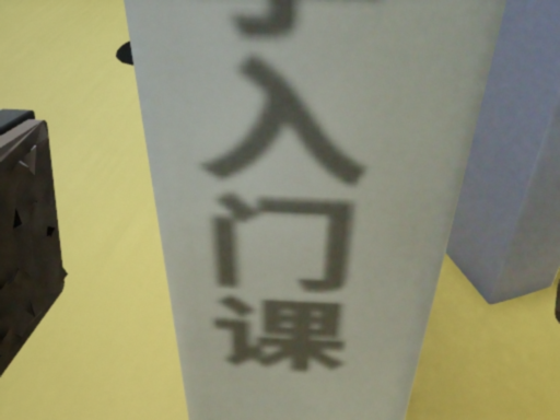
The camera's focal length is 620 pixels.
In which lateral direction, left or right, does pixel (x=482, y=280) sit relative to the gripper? Pixel (x=482, y=280)? right.
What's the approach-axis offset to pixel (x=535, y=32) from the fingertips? I'd say 14.0 centimetres.
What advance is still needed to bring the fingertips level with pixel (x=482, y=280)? About 16.3 centimetres.
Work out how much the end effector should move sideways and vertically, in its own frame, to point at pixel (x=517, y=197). It's 7.9 centimetres right and 5.2 centimetres down.
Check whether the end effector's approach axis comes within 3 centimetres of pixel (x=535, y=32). no
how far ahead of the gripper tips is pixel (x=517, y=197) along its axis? 14.5 centimetres from the fingertips.
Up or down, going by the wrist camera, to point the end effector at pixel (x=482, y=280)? Move the hand down.
